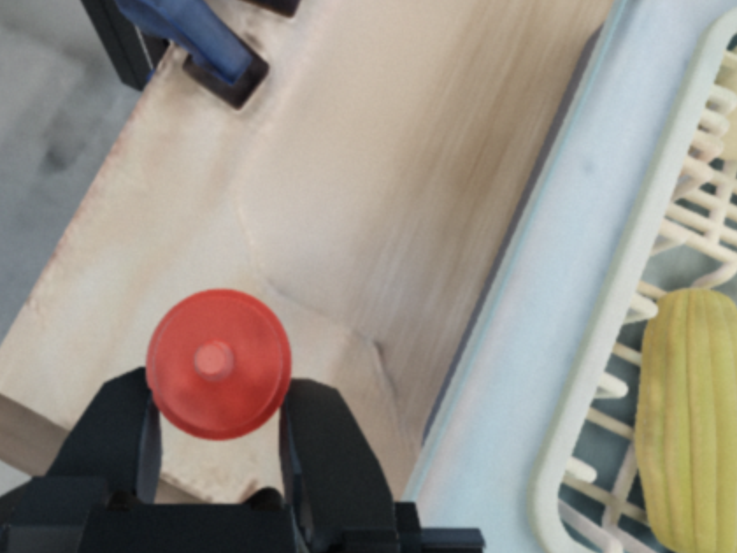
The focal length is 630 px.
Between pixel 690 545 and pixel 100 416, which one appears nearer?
pixel 100 416

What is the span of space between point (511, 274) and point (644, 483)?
0.287 ft

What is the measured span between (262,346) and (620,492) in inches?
6.39

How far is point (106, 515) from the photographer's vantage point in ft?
0.257

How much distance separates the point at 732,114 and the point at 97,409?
22.4 centimetres

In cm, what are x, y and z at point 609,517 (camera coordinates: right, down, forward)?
(8.0, 8.2, 24.3)

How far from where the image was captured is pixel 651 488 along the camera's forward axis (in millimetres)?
226

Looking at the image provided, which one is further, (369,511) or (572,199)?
(572,199)

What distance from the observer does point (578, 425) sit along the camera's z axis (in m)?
0.189

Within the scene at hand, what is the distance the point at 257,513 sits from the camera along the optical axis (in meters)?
0.082

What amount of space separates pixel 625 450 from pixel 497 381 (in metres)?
0.088

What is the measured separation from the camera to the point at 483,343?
0.640 feet

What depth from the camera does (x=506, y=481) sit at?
19.0cm

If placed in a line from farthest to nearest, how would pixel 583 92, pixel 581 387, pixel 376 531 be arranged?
pixel 583 92 → pixel 581 387 → pixel 376 531

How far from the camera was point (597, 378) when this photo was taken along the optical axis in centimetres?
19.2

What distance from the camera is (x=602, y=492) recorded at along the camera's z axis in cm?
24.3

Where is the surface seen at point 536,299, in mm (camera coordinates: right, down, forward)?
(48, 6, 199)

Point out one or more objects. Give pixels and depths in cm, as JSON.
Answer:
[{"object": "yellow corn cob", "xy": [708, 429], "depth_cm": 21.7}]
